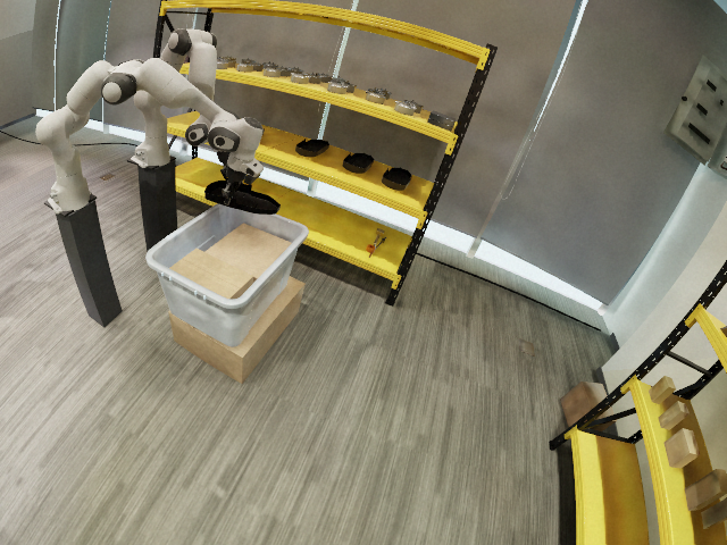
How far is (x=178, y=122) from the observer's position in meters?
1.850

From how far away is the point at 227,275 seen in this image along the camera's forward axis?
1151mm

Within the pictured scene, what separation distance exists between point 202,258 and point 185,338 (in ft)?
1.311

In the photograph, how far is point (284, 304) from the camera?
1.464m

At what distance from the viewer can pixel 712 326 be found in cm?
68.4

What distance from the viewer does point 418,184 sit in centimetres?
187.8

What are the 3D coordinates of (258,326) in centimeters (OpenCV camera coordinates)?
(-43.7, 22.4, 132.8)

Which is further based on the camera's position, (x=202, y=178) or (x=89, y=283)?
(x=202, y=178)

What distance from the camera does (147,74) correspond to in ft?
2.321

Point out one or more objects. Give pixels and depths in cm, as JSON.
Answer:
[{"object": "cardboard box", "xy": [230, 363], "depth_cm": 125.5}, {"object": "plastic box", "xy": [233, 328], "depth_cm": 111.5}]

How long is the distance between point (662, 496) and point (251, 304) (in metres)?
1.626

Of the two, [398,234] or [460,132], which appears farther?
[398,234]

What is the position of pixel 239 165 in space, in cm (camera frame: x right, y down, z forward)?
(-41.9, -36.2, 103.1)

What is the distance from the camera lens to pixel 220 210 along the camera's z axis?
1396mm

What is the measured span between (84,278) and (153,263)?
18.93 inches

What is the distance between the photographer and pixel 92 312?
4.046 ft

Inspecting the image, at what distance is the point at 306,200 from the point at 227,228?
0.831 m

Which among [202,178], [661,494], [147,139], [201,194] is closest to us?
[661,494]
